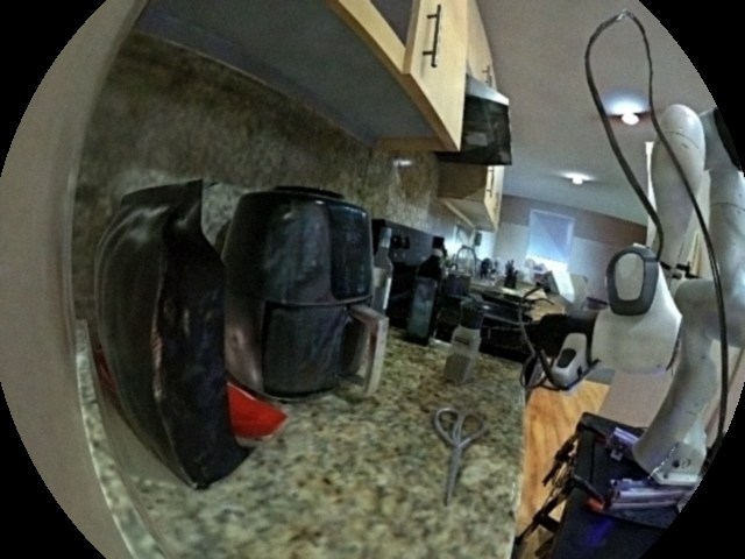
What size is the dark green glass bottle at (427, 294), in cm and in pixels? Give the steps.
Actual size ≈ 28.0 cm
Edge pixels: (417, 345), (437, 247)
Size in pixels = sqrt((437 - 417)^2 + (345 - 247)^2) = 100 px
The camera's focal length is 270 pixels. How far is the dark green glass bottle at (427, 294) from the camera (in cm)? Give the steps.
Depth = focal length * actual size / size in pixels = 270 * 28.0 / 100 = 75.6 cm
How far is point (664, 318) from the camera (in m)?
0.18
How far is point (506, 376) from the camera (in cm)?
57.8
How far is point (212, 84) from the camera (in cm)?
33.7
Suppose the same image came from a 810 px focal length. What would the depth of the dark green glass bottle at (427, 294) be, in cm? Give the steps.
Depth = focal length * actual size / size in pixels = 810 * 28.0 / 100 = 226.8 cm
